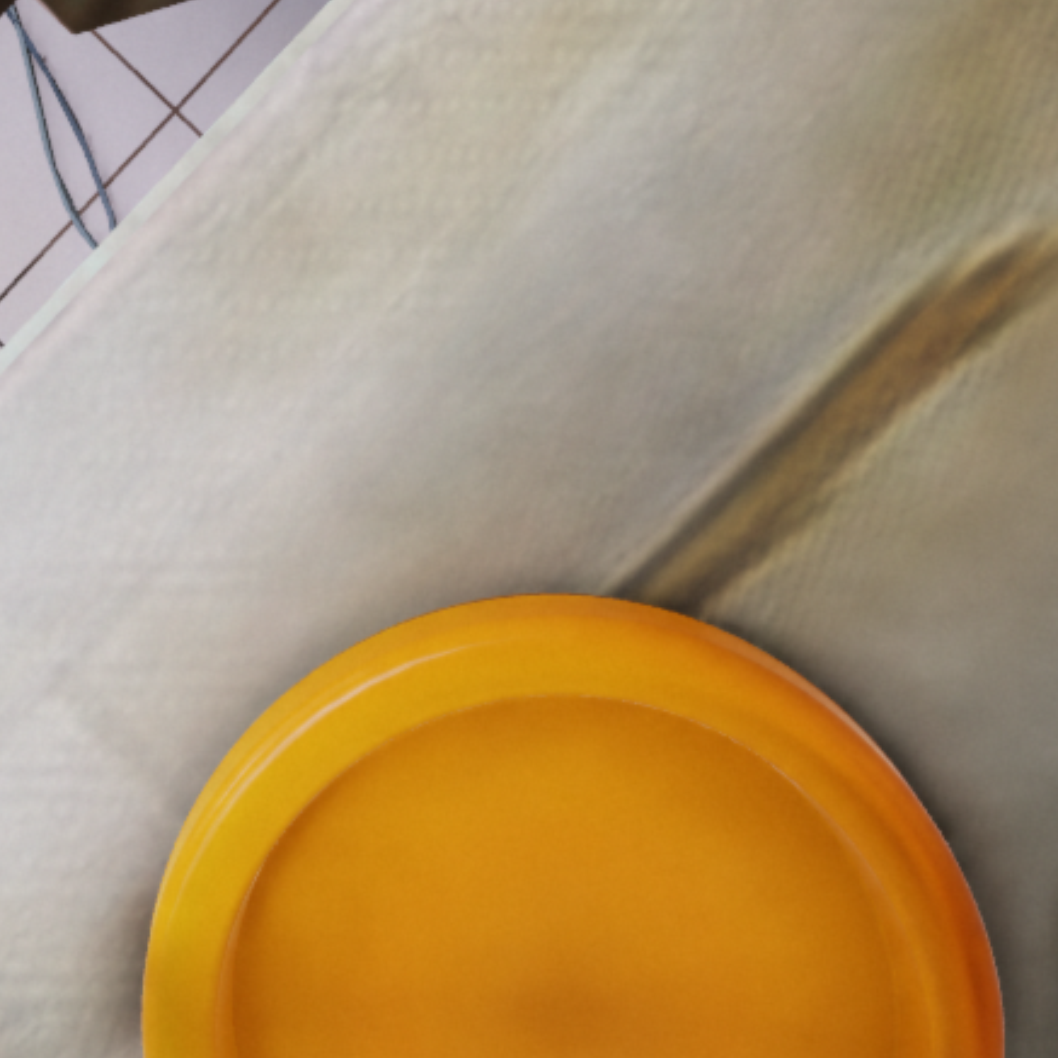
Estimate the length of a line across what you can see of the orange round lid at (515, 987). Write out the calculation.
Physical size ~ 7.6 cm
Edges: (143, 987), (999, 987)
Size in the image = 999 - 143 = 856 px
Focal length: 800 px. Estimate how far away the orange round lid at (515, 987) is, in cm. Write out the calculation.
Depth = focal length * physical size / size in the image = 800 * 7.6 / 856 = 7.1 cm
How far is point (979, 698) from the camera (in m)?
0.078
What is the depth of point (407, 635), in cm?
7.3
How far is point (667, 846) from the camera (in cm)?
7.6
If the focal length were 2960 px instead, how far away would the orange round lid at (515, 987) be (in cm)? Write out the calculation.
Depth = focal length * physical size / size in the image = 2960 * 7.6 / 856 = 26.3 cm
